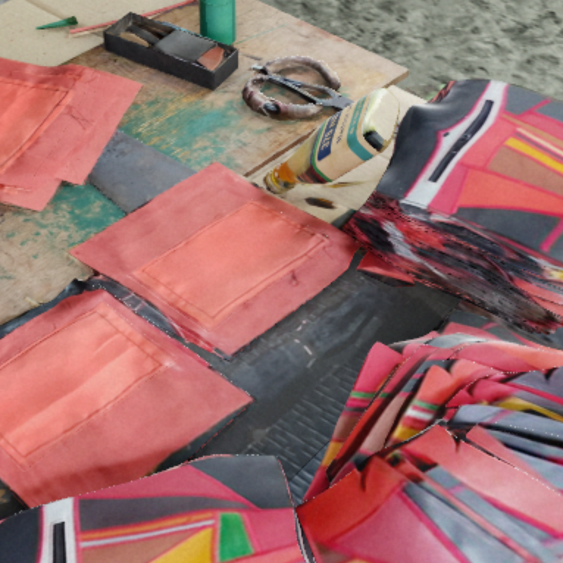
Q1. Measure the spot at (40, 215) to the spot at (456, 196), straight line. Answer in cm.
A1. 47.4

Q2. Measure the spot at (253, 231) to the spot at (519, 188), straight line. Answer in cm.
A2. 30.4

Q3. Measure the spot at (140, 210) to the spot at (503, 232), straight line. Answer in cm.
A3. 42.8

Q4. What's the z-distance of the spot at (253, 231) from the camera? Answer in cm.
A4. 127.6

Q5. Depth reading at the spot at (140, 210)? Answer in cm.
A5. 131.7

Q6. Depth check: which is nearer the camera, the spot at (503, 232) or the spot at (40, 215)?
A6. spot at (503, 232)

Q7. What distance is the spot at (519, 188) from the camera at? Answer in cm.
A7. 112.7

